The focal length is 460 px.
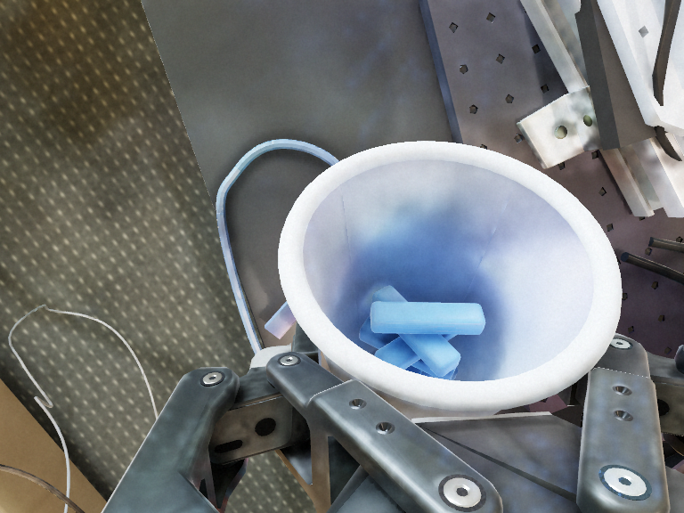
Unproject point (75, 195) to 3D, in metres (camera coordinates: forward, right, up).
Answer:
(0.935, -0.540, 0.123)

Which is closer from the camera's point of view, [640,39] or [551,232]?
[551,232]

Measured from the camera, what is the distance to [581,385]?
0.129 metres

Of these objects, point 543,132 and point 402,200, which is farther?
point 543,132

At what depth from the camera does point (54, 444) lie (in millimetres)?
891

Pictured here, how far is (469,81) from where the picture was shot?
0.290 m

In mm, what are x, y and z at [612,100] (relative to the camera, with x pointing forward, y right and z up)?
(252, 147, 85)

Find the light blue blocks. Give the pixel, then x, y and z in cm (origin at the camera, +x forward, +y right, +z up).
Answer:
(410,337), at (16.6, 2.5, -2.9)

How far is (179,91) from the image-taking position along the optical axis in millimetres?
274

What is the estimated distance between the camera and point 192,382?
0.359 feet

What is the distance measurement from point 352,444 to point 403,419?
0.42 inches

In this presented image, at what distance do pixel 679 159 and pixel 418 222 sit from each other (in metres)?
0.202

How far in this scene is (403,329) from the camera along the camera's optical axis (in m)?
0.162

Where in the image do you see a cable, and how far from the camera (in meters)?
[226, 182], 0.278 meters

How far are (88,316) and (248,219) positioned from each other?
0.818 metres

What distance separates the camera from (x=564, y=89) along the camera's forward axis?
0.301 meters

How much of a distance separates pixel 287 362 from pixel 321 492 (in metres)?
0.031

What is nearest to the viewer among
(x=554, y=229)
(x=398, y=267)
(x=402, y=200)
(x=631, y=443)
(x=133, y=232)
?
(x=631, y=443)

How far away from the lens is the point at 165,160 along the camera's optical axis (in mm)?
944
